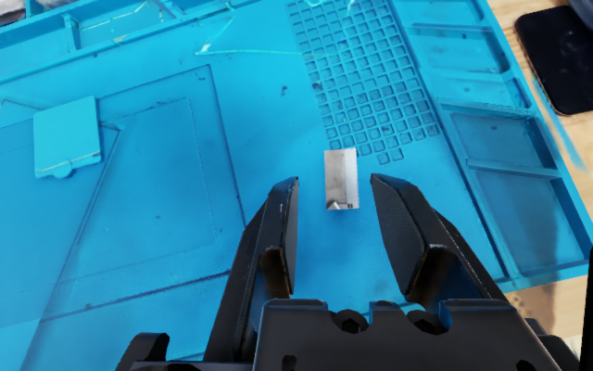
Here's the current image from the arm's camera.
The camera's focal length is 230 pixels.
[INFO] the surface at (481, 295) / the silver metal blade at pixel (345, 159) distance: 0.095 m.
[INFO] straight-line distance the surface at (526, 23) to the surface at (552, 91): 0.046 m.
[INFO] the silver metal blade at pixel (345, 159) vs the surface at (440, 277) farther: The silver metal blade at pixel (345, 159).
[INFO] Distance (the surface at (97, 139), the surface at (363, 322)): 0.193 m.
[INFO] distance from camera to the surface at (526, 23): 0.140 m.
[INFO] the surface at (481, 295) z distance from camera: 0.047 m.
